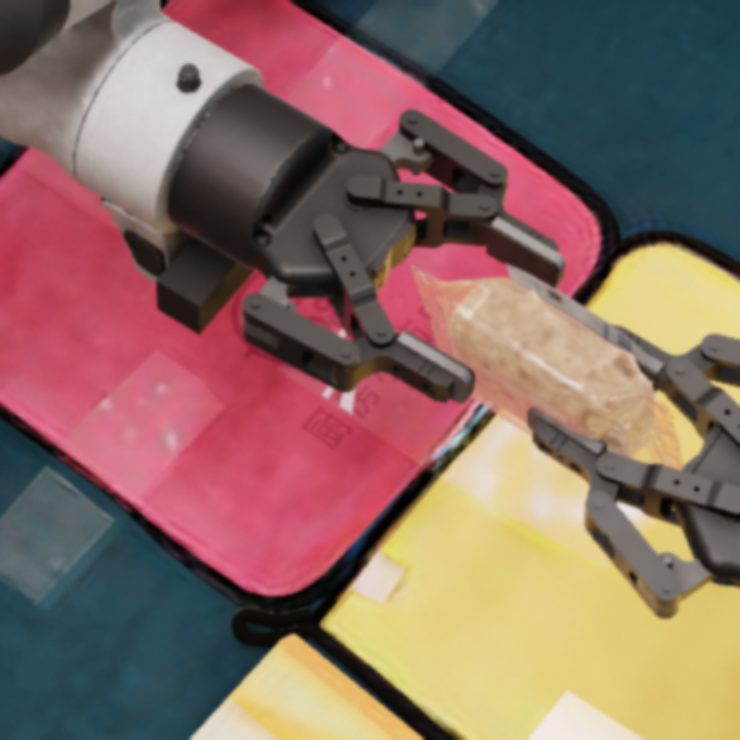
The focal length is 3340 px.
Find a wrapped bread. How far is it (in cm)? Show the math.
Location: (595, 396)
Edges: (416, 282), (679, 447)
Apparent size = sqrt((679 - 416)^2 + (447 - 282)^2) = 310 px
Actual size: about 13.6 cm
Distance from the camera = focal length * actual size / apparent size = 3340 * 13.6 / 310 = 146.5 cm
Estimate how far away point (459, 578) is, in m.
1.66
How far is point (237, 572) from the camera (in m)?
1.68
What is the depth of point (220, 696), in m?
1.65
